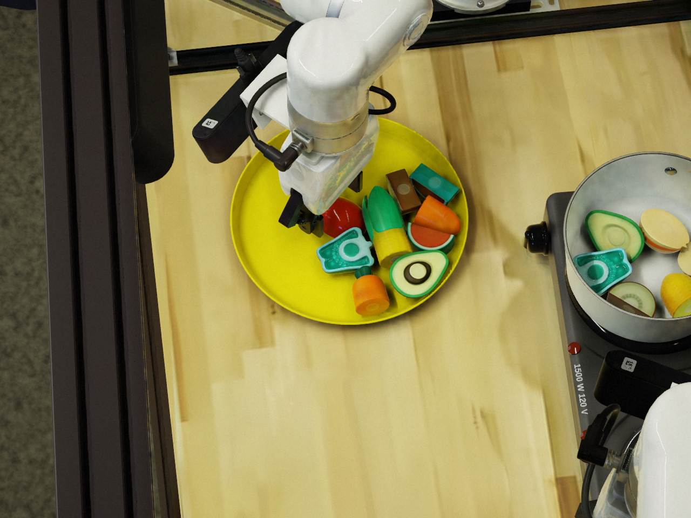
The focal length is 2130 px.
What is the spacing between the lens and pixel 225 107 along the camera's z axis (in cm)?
210.5

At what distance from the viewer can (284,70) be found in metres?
2.11

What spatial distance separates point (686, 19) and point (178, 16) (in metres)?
0.56

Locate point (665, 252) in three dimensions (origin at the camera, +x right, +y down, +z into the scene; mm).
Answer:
(320, -6, 2132)

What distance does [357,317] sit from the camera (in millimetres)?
2204

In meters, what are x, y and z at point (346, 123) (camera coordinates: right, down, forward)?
(0.001, -0.128, 2.020)

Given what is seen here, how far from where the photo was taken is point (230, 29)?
7.760ft

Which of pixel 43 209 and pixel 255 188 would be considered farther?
pixel 43 209

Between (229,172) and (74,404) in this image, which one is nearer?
(74,404)

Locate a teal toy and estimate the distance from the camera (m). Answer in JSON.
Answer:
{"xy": [347, 253], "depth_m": 2.215}

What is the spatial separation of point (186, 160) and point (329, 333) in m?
0.26

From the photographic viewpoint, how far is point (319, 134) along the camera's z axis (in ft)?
6.66

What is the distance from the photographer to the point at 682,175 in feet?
7.00

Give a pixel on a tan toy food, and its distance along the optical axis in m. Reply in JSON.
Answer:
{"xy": [661, 239], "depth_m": 2.122}

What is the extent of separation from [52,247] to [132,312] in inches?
2.16

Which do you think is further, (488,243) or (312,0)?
(488,243)

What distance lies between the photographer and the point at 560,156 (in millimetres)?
2295

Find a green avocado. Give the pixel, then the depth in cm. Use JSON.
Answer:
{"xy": [417, 271], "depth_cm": 219.4}

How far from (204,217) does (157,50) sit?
1102 mm

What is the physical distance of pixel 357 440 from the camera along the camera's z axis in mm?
2148
